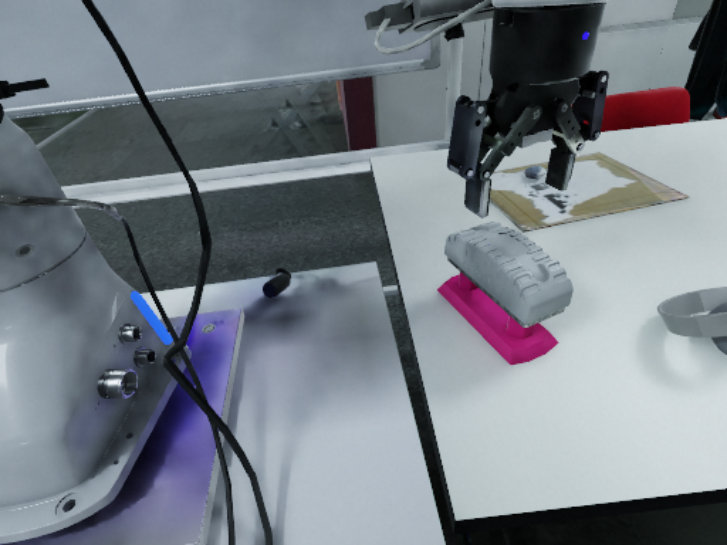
(1) 70 cm: is point (4, 537) farther than that from the camera? Reply YES or NO.
Solution: NO.
(2) I want to know how far point (625, 100) is from the camera. A rough figure will do.
Solution: 107 cm.
(3) Point (257, 226) closer than 150 cm to the lens? Reply YES or NO.
Solution: NO.
